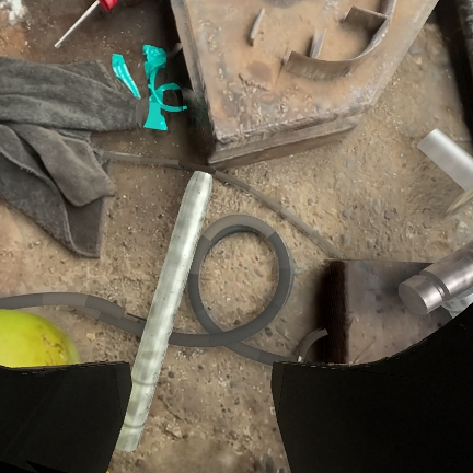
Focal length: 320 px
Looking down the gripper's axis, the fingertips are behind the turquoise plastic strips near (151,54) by 38.6 centimeters.
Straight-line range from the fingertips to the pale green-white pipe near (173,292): 27.1 centimeters.
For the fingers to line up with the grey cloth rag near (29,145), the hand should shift 21.2 centimeters left.
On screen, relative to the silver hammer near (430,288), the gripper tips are lower.
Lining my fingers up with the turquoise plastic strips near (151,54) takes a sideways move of 7.6 centimeters left.
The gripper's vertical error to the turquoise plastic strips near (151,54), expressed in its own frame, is 14.7 centimeters up.
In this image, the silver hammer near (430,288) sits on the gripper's right.
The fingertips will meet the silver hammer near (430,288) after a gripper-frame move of 21.5 centimeters right, 8.1 centimeters down and 18.2 centimeters forward.
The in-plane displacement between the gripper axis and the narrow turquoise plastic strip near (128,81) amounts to 10.6 centimeters left and 11.4 centimeters up.
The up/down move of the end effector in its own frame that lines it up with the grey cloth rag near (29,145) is 4.1 centimeters up.
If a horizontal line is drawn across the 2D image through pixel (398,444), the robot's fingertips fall above it.
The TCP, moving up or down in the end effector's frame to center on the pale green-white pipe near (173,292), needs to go 12.1 centimeters down.
